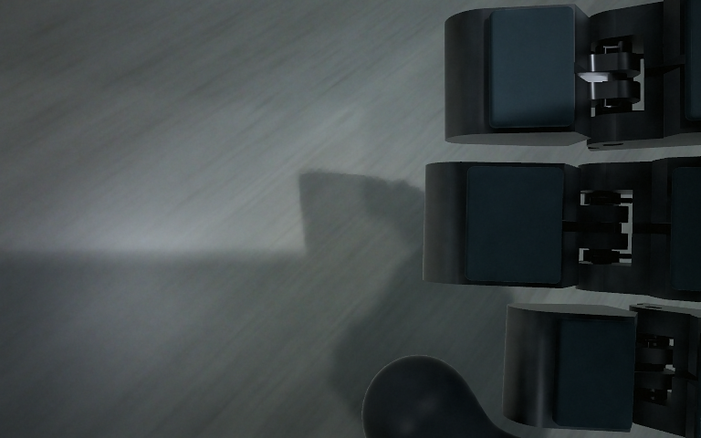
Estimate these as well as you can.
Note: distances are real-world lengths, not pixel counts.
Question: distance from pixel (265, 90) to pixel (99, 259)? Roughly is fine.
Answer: 0.07 m

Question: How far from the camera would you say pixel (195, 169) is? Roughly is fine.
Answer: 0.16 m

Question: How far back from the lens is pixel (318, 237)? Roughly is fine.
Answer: 0.17 m

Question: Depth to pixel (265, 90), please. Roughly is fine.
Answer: 0.18 m

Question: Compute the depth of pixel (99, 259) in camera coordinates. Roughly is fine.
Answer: 0.14 m

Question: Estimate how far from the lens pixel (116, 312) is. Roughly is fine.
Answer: 0.14 m

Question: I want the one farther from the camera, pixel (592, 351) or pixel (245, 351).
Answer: pixel (245, 351)

